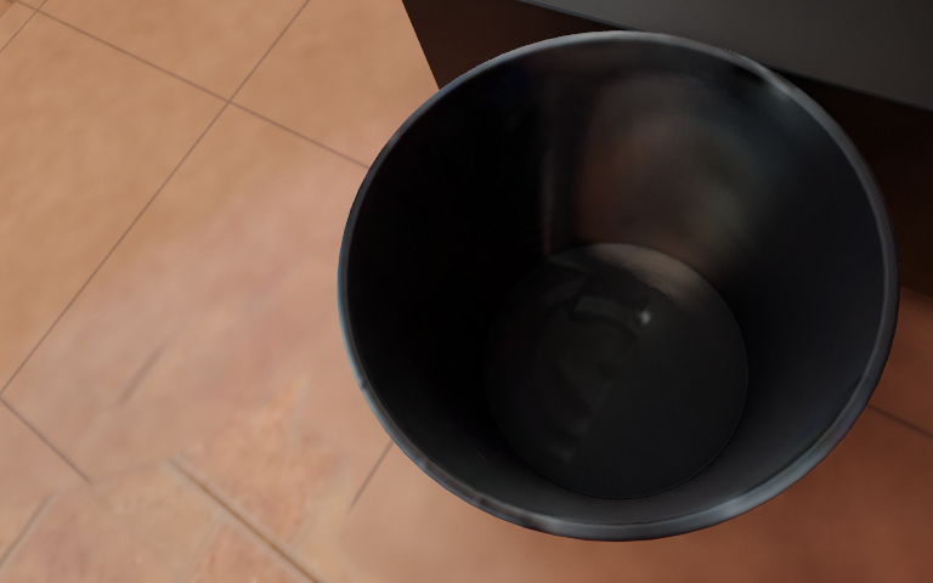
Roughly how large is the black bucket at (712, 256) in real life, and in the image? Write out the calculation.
Physical size ≈ 31.2 cm
Edge pixels: (336, 286), (900, 286)
Size in pixels = 900 - 336 = 564 px
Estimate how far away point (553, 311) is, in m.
0.62
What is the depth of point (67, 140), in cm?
88.3
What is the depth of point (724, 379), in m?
0.56
